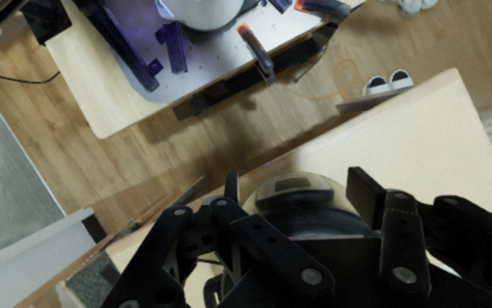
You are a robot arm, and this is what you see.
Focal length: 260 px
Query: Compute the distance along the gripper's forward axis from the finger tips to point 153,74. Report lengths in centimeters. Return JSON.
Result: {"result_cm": 38.6}
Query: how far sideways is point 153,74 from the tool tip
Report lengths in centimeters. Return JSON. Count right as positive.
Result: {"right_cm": -21.1}
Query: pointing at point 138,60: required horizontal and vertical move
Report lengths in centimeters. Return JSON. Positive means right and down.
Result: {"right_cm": -22.9, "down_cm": -8.3}
